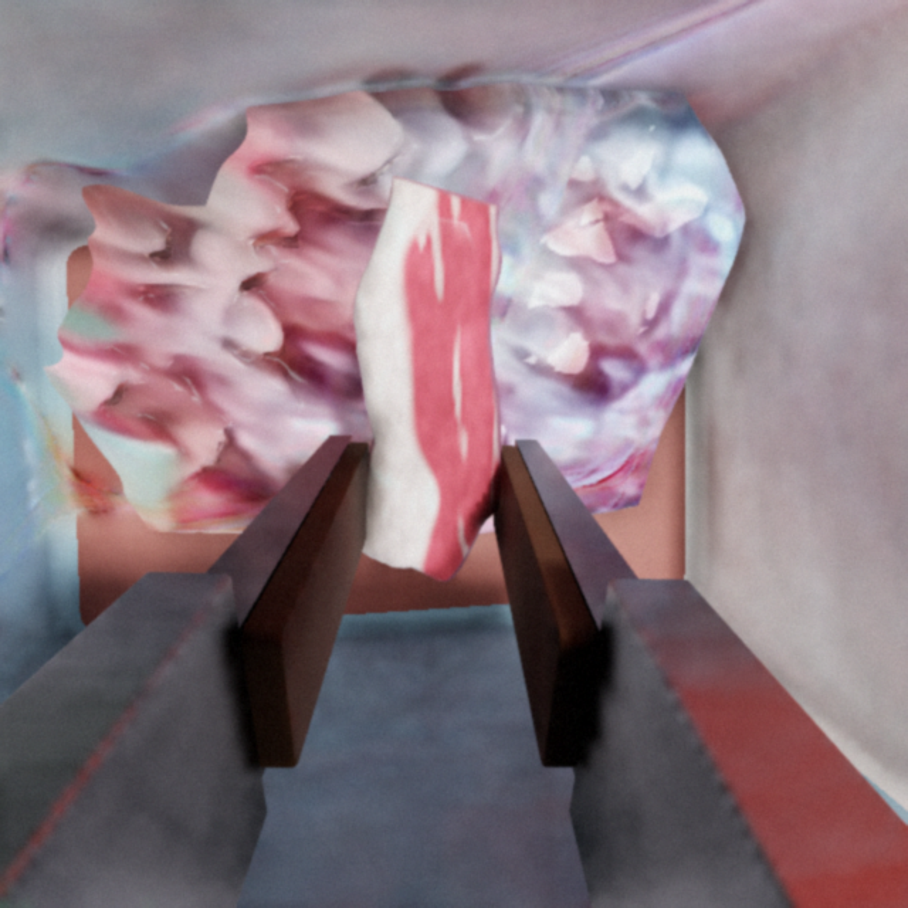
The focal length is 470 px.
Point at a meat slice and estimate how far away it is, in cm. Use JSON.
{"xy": [429, 270], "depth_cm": 6.3}
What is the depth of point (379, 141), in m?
0.101
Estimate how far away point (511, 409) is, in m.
0.139
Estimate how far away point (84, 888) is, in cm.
2.0
